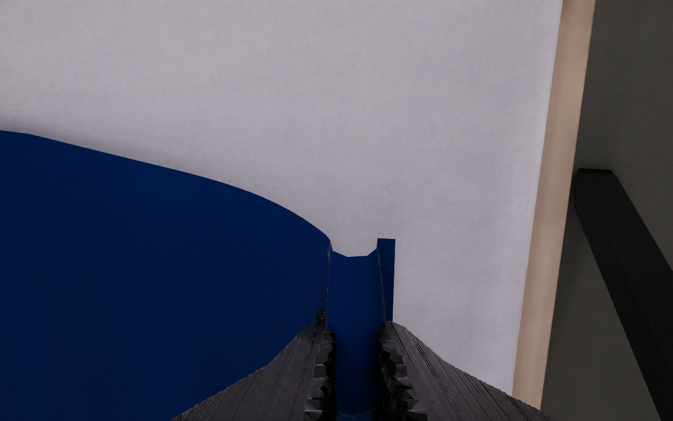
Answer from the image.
> depth from camera for the spot at (594, 406)
Reply in plain English.
Estimated at 102.8 centimetres.
> Find the distance between the spot at (492, 337) and the camera. Reply in plain English.
22.5 centimetres from the camera.
> Measure the straight-line distance from the spot at (437, 152) to the spot at (670, 14). Reply in plain English.
Just about 72.4 centimetres.
> For this image, is the spot at (670, 14) less than 200 centimetres away from the camera? Answer yes or no.
yes
> How far does the spot at (437, 152) lie from the point of view of this shot? Reply in plain English.
Its depth is about 20.4 centimetres.
> Farther one, the spot at (312, 386) or the spot at (383, 31)? Reply in plain English.
The spot at (383, 31) is deeper.
